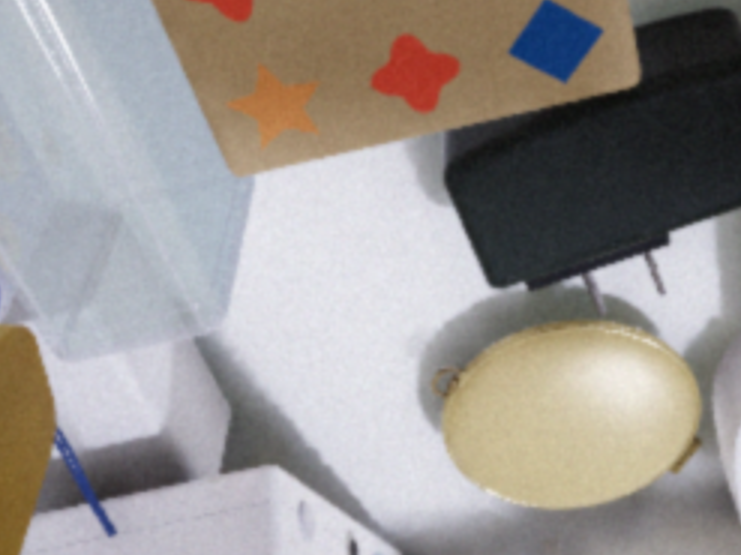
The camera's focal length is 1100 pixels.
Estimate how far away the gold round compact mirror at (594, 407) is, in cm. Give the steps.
True size ≈ 5.6 cm
Edge pixels: (447, 446), (695, 381)
Size in the image = sqrt((695 - 447)^2 + (446 - 381)^2) = 256 px
Distance from the camera = focal length * true size / size in the image = 1100 * 5.6 / 256 = 24.1 cm
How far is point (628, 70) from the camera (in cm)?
14.0
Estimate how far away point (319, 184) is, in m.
0.21
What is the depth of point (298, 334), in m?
0.23
